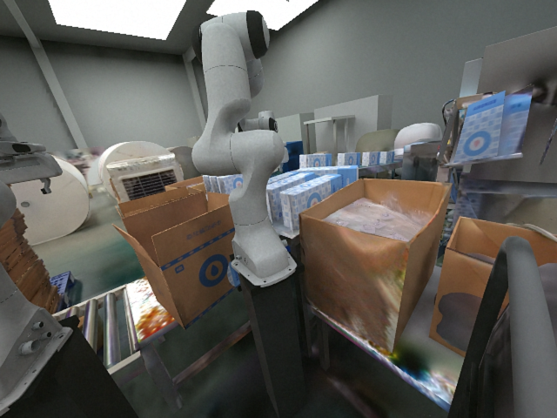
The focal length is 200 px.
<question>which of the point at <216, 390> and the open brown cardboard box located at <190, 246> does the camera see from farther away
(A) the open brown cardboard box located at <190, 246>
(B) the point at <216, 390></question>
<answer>(B)</answer>
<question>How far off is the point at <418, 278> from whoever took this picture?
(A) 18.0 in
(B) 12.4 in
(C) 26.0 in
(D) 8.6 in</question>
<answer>(C)</answer>
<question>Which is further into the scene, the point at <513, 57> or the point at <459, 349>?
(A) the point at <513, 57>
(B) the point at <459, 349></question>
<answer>(A)</answer>
